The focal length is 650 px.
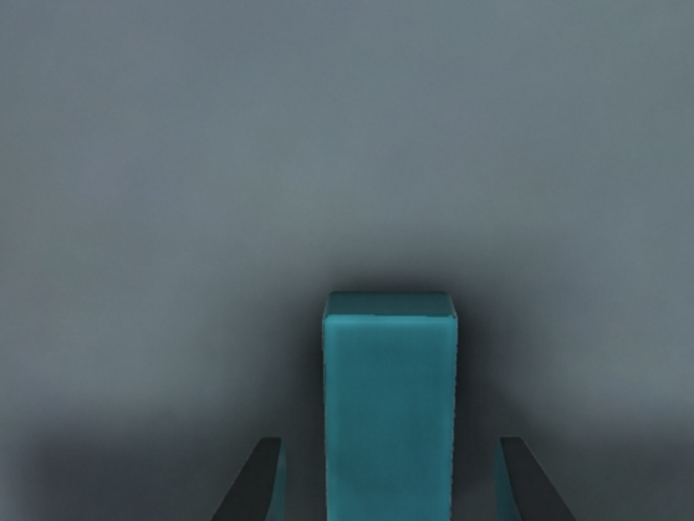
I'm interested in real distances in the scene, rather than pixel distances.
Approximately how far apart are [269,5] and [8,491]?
128mm

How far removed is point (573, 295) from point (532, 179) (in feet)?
0.090

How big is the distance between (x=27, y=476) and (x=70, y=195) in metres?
0.070

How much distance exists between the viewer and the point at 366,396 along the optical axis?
0.428 feet

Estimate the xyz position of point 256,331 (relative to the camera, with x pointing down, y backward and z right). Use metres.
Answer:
(0.016, -0.145, -0.020)

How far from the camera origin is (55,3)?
0.127 m

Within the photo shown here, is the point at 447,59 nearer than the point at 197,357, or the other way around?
the point at 447,59

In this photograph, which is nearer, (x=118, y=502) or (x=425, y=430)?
(x=425, y=430)

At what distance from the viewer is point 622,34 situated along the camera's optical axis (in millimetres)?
124

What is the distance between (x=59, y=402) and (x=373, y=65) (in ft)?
0.338

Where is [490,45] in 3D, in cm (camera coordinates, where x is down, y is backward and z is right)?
(-4.2, -12.6, 2.8)

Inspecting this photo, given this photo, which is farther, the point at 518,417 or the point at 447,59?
the point at 518,417

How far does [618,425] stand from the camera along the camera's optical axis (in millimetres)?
148

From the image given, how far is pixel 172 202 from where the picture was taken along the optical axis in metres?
0.137

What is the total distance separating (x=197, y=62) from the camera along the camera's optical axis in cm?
12.9

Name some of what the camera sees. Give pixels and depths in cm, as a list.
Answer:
- short teal block (381, 381): 13.0 cm

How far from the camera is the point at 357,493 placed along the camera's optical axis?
0.137m

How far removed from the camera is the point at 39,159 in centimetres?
13.6
